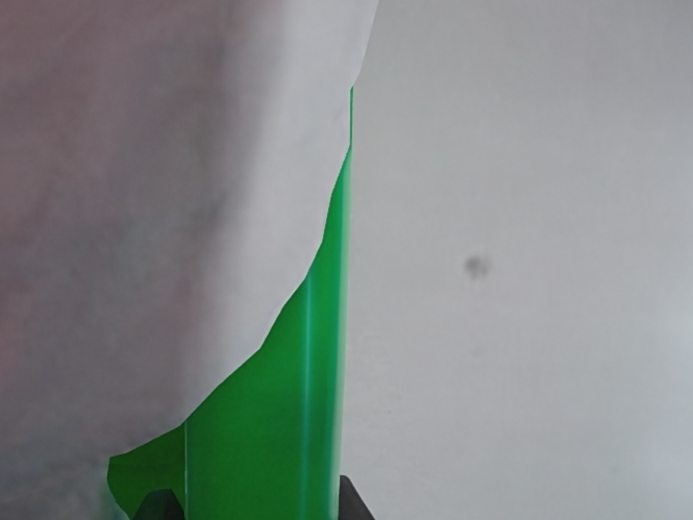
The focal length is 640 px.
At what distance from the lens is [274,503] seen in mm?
70

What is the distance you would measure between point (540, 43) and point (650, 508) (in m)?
0.125

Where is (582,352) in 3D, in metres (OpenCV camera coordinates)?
(0.060, 0.024, 0.172)

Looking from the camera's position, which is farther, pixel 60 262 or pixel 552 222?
pixel 552 222

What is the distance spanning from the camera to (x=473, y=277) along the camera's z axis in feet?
0.552

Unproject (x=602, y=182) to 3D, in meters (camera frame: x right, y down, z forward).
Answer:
(0.061, -0.019, 0.161)

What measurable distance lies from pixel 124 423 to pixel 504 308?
13.8 cm

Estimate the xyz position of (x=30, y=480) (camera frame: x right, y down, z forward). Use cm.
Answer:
(-2.1, 1.4, 4.0)

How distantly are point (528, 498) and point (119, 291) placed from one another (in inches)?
6.70

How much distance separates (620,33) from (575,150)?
0.028m

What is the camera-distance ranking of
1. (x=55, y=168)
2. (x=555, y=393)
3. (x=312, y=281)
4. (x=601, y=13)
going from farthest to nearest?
(x=555, y=393) > (x=601, y=13) > (x=312, y=281) > (x=55, y=168)

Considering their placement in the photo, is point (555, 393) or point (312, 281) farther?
point (555, 393)

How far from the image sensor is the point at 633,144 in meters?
0.158

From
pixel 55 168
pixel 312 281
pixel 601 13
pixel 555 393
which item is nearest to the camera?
pixel 55 168

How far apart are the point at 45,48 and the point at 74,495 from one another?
3.8cm

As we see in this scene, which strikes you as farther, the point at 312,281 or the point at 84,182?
the point at 312,281

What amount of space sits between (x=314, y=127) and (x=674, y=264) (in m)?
0.146

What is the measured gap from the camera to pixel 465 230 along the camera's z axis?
165 millimetres

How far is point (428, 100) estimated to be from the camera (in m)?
0.158

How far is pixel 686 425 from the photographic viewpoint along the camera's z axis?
0.574 feet

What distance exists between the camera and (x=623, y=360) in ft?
0.563

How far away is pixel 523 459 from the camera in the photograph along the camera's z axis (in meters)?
0.180

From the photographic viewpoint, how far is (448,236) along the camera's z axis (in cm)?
16.6
